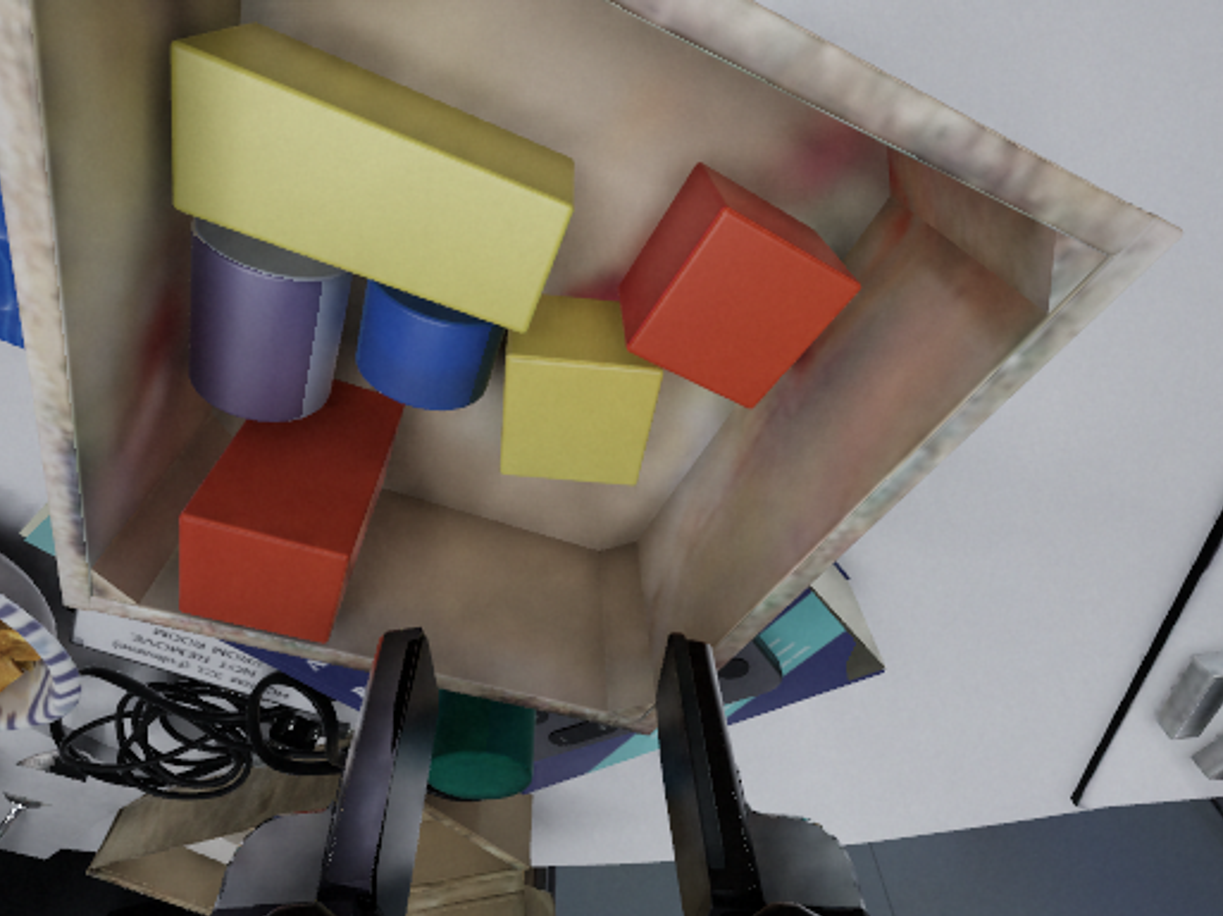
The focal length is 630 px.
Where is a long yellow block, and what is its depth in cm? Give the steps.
Location: (380, 189)
Edge pixels: (172, 100), (562, 240)
Span in pixels = sqrt((562 - 172)^2 + (240 - 100)^2) = 414 px
True span: about 5.8 cm
Distance from the camera = focal length * true span / span in pixels = 630 * 5.8 / 414 = 8.8 cm
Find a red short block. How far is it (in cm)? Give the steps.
Location: (690, 294)
Edge pixels: (683, 376), (786, 212)
Span in pixels = sqrt((786 - 683)^2 + (376 - 212)^2) = 194 px
True span: about 3.6 cm
Distance from the camera = focal length * true span / span in pixels = 630 * 3.6 / 194 = 11.7 cm
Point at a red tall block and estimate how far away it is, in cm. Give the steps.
Location: (237, 528)
Edge pixels: (205, 477), (366, 531)
Span in pixels = sqrt((366 - 205)^2 + (531 - 477)^2) = 170 px
True span: about 3.0 cm
Distance from the camera = focal length * true span / span in pixels = 630 * 3.0 / 170 = 11.1 cm
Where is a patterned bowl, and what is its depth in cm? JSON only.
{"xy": [48, 690], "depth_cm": 28.4}
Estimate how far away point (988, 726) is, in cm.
35.0
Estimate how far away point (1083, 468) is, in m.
0.230
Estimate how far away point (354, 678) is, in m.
0.247
